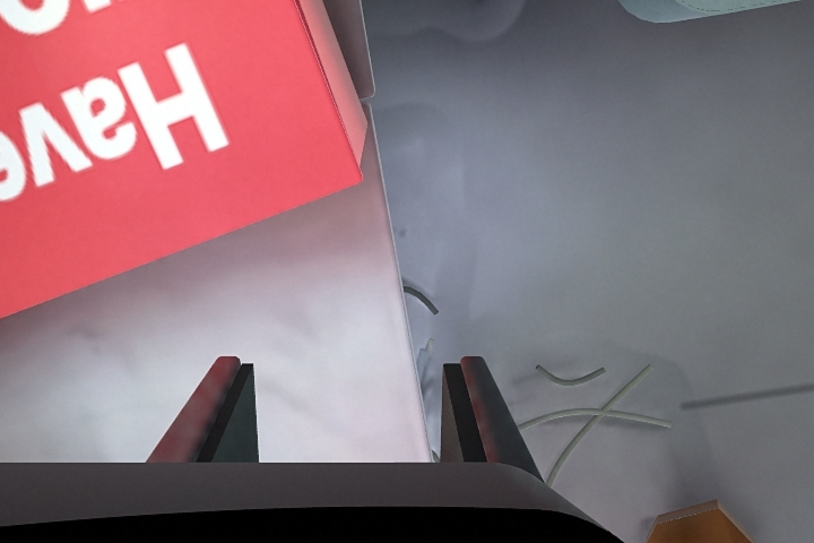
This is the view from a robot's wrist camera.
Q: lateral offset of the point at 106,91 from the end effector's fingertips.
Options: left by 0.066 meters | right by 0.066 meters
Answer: left by 0.066 meters
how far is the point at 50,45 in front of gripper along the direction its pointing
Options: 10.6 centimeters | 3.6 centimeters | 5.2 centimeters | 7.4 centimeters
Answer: 7.4 centimeters
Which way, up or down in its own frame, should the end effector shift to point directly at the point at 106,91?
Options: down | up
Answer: up
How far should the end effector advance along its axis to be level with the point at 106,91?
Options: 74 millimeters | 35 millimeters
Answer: 74 millimeters
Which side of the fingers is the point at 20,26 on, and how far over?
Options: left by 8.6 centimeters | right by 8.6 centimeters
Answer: left by 8.6 centimeters
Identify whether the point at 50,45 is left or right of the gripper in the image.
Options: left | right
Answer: left
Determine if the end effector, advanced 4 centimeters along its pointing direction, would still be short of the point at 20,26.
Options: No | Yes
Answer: Yes
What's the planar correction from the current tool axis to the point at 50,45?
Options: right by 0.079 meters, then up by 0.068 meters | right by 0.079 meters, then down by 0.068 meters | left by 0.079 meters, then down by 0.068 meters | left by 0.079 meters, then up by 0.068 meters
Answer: left by 0.079 meters, then up by 0.068 meters
